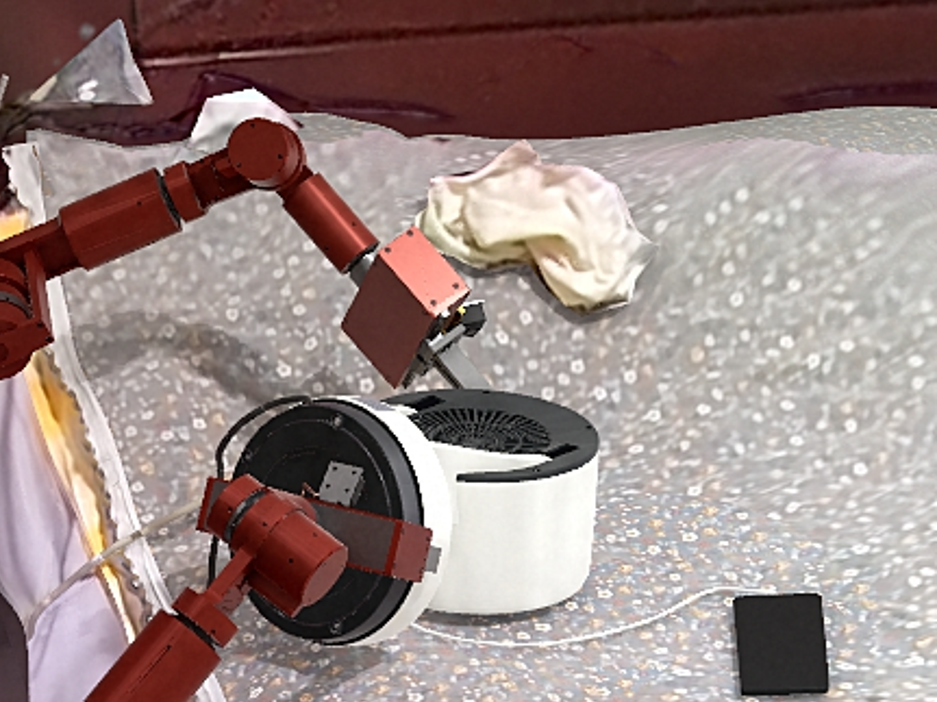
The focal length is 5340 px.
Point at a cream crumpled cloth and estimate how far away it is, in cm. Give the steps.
Location: (490, 201)
Opposite edges: (439, 176), (643, 269)
Size in pixels = sqrt((643 - 439)^2 + (269 - 176)^2) = 224 px
Actual size ≈ 20.2 cm
Depth = focal length * actual size / size in pixels = 5340 * 20.2 / 224 = 481.6 cm
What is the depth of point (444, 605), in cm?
432.2
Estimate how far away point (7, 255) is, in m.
4.534
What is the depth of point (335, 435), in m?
4.235
